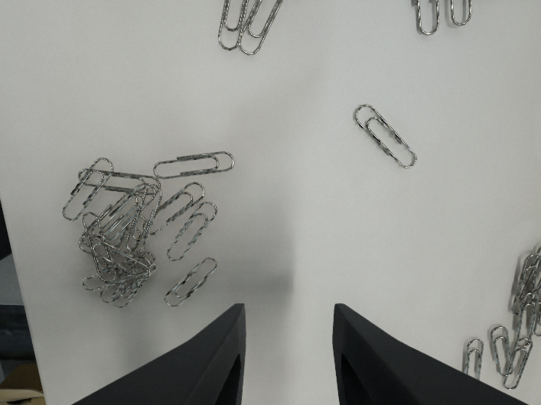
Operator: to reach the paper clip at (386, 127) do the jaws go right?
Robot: yes
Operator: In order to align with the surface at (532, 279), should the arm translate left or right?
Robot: Right.
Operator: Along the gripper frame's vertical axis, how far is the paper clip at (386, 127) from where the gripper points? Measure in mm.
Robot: 53mm up in the wrist view.
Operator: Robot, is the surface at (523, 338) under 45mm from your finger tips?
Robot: no
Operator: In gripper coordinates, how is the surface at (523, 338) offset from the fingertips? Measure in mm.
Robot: Move 100mm right, 33mm down and 33mm forward.
